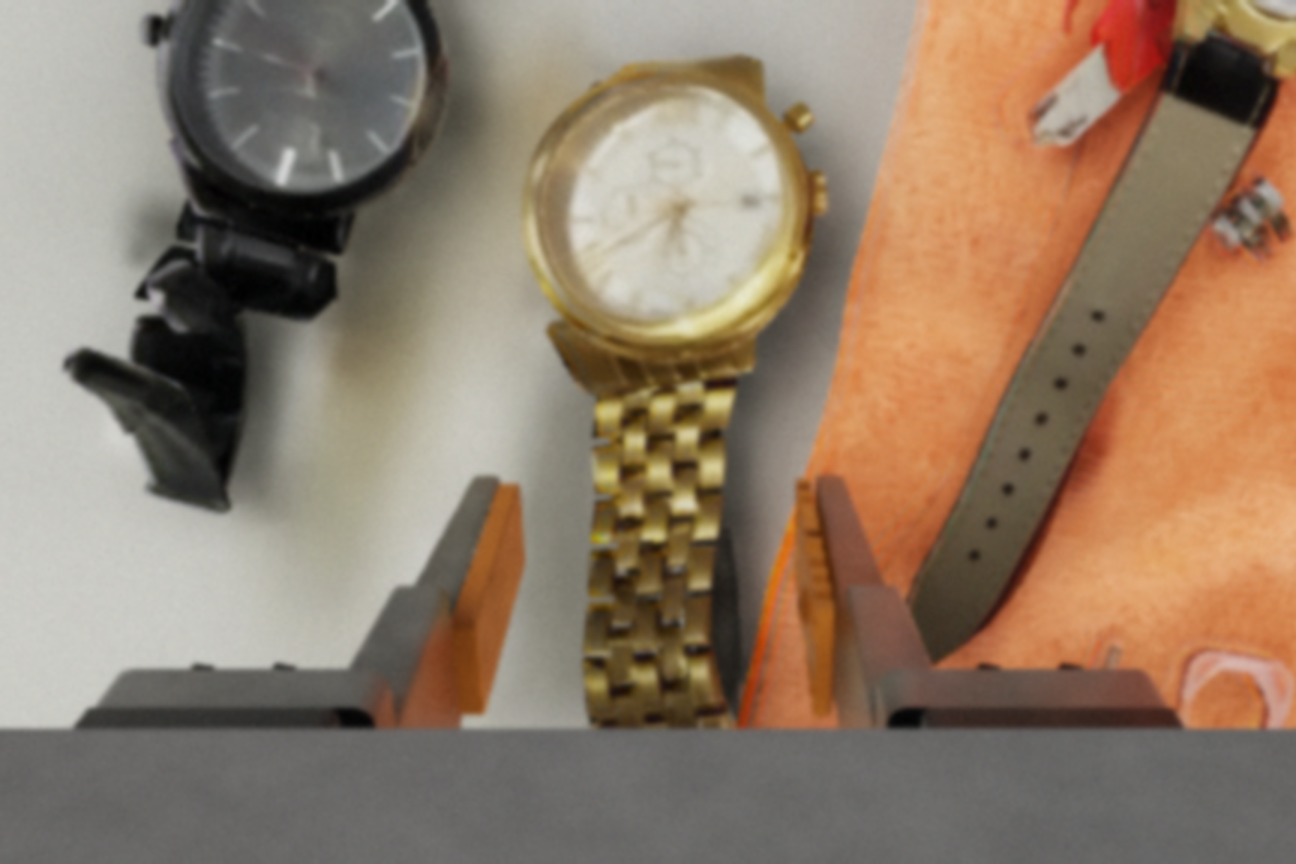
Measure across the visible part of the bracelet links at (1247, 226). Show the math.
Actual span ≈ 1.3 cm
Endpoints: (1225, 248), (1279, 195)
Apparent span = sqrt((1279 - 1225)^2 + (248 - 195)^2) = 76 px
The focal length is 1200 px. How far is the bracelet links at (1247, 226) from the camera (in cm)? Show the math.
Distance = focal length * actual span / apparent span = 1200 * 1.3 / 76 = 20.5 cm
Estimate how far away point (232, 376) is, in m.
0.206
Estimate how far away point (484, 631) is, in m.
0.150
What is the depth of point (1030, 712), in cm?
11.0
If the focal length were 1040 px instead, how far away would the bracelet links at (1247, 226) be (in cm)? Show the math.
Distance = focal length * actual span / apparent span = 1040 * 1.3 / 76 = 17.8 cm
